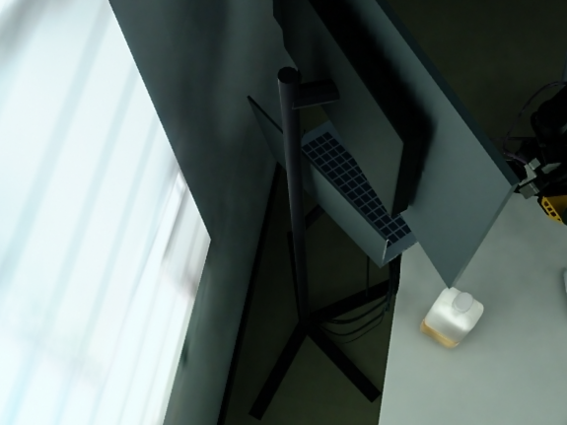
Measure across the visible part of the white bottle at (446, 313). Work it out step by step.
Actual size ≈ 8.3 cm
Edge pixels: (433, 304), (471, 329)
Size in pixels = √((471 − 433)² + (329 − 304)²) = 45 px
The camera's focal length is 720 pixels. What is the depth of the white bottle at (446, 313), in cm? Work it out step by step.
Depth = focal length × actual size / size in pixels = 720 × 8.3 / 45 = 132.8 cm
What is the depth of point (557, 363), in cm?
149.5
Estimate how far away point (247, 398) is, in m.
2.185
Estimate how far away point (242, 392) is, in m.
2.192
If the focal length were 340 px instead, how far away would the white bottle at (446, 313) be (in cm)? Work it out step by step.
Depth = focal length × actual size / size in pixels = 340 × 8.3 / 45 = 62.7 cm
